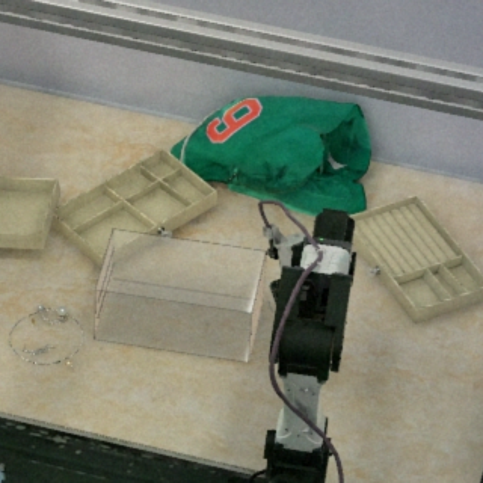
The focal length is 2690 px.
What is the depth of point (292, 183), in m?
4.164
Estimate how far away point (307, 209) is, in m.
4.201
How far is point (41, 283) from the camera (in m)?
4.081
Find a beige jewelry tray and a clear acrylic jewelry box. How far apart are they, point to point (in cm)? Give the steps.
Beige jewelry tray: at (391, 239), depth ≈ 414.2 cm
Clear acrylic jewelry box: at (171, 298), depth ≈ 391.0 cm
Gap across the image ≈ 35.5 cm
Depth gap = 414.2 - 391.0 = 23.2 cm
Distance = sqrt(gap across the image^2 + depth gap^2) = sqrt(35.5^2 + 23.2^2) = 42.4 cm
